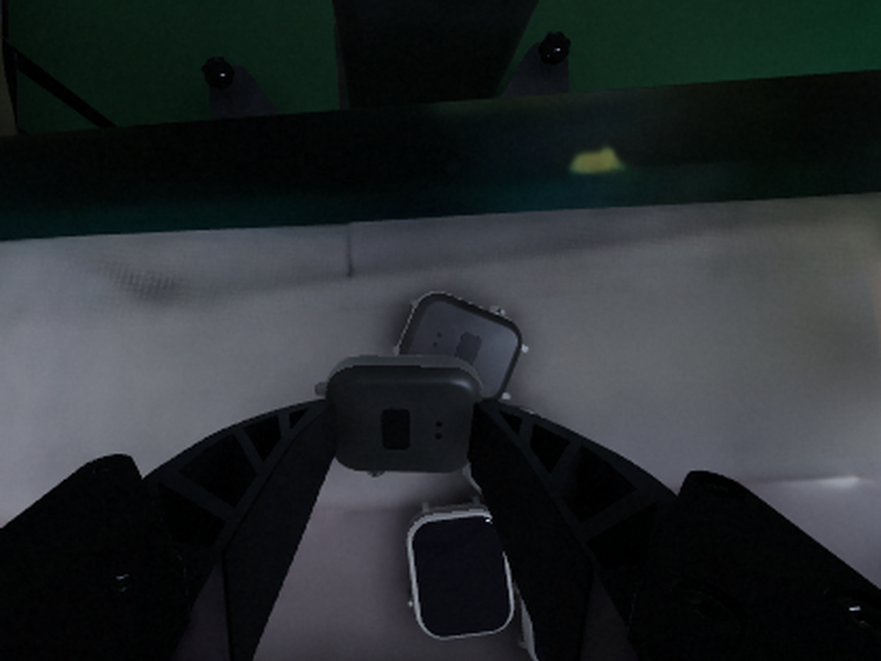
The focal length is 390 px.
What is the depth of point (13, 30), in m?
0.97
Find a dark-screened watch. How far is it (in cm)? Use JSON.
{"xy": [453, 535], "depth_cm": 14.5}
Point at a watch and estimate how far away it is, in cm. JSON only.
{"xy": [415, 400], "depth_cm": 10.7}
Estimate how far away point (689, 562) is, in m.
0.04
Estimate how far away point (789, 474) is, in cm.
15.8
